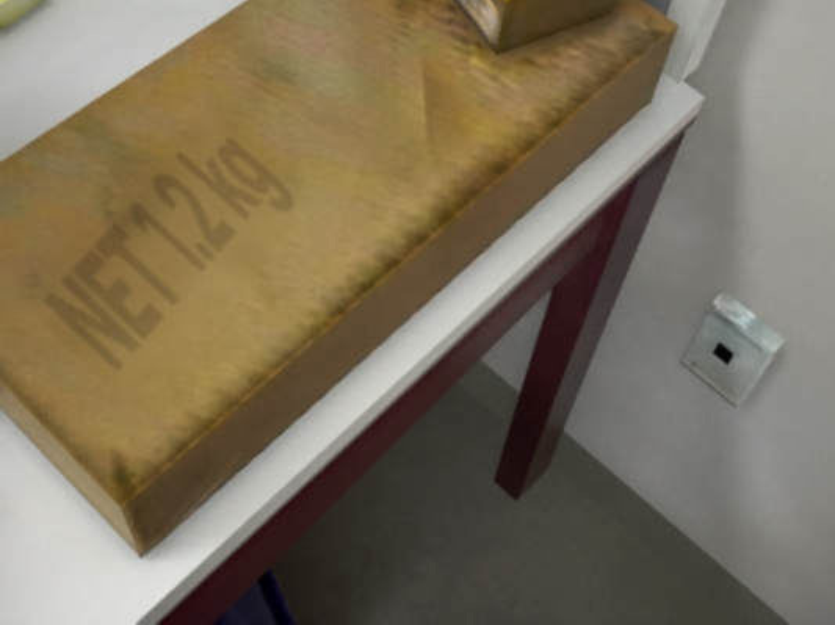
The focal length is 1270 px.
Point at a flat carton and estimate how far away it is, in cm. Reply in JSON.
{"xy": [253, 301], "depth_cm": 65.3}
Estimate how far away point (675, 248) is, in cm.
105.3
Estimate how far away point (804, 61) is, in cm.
81.8
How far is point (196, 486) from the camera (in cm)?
65.2
